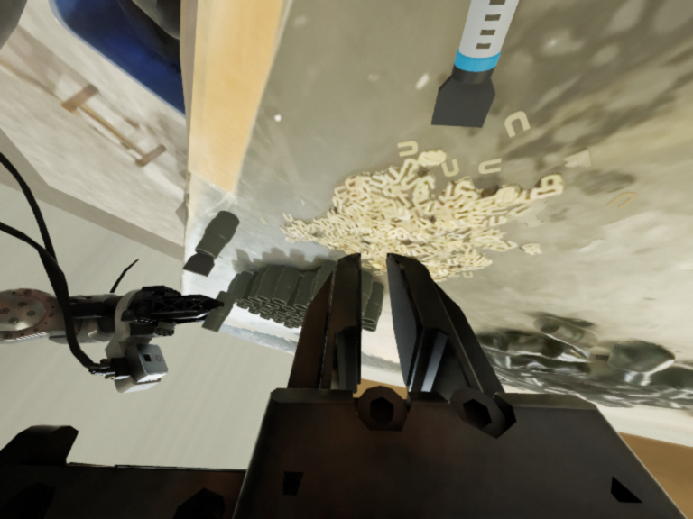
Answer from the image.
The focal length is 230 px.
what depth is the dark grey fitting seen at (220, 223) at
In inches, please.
Roughly 9.4 inches.
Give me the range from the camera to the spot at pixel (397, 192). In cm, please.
15.8 centimeters or so.
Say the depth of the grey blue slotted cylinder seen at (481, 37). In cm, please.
8.1 centimeters.
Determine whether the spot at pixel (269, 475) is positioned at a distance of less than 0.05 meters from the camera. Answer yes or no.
yes
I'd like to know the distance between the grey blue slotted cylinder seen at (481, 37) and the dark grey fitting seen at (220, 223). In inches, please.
Roughly 9.4 inches in a straight line.
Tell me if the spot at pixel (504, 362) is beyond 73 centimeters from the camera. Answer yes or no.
no
